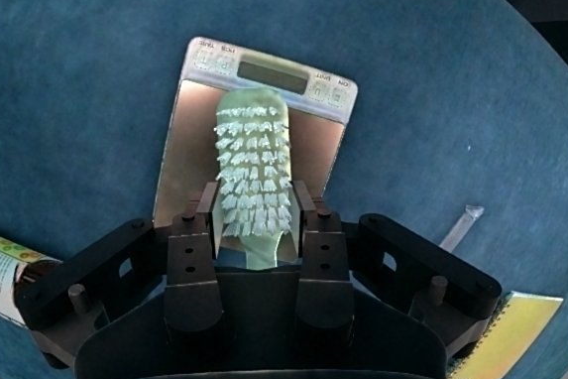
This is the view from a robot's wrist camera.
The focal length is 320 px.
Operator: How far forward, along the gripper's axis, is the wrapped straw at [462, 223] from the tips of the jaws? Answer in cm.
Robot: Estimated 4.5 cm.
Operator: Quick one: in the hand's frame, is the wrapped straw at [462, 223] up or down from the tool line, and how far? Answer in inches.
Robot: Move the gripper 1.8 in down.
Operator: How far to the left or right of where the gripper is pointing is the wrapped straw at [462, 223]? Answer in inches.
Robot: 6.4 in to the right, more or less.
